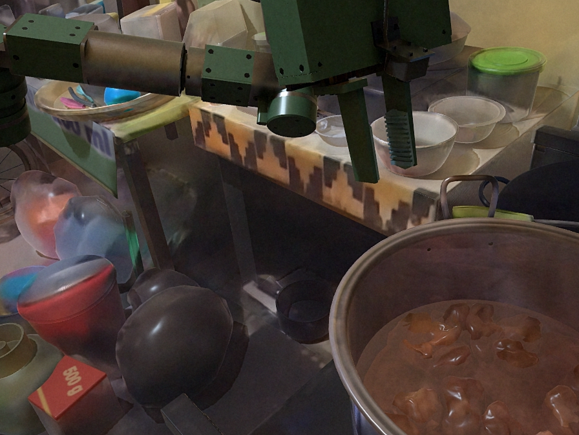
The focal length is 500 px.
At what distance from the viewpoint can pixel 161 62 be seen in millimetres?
589

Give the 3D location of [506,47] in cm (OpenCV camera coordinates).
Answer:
(52.0, -40.8, 121.5)

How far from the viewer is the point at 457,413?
1.562ft

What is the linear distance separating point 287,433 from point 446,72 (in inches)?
35.49

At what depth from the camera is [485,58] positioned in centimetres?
118.3

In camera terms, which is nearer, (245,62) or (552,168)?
(245,62)

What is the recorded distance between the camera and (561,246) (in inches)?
20.16

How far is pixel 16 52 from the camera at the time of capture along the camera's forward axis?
0.568 m

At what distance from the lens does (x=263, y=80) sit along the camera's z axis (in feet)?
1.987

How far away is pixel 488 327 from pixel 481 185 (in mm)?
281

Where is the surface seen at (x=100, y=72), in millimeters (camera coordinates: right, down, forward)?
(-225, -173, 588)

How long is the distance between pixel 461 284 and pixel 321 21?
1.182 feet

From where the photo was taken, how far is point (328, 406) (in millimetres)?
616

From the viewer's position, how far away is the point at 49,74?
588 mm

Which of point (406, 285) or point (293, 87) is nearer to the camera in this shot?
point (293, 87)

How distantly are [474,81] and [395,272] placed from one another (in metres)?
0.770

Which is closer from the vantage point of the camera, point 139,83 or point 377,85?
point 139,83

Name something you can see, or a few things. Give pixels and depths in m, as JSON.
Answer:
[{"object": "container", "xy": [513, 87], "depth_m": 1.104}, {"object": "large silver pot", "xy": [508, 257], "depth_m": 0.549}, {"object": "meat", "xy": [452, 332], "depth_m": 0.540}]
